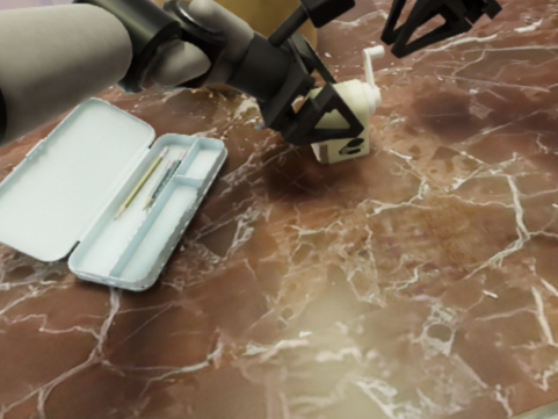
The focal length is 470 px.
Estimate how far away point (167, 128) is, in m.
0.61
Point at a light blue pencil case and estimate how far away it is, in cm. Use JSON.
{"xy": [72, 161], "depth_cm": 51.7}
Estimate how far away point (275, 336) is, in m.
0.40
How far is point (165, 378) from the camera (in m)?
0.38
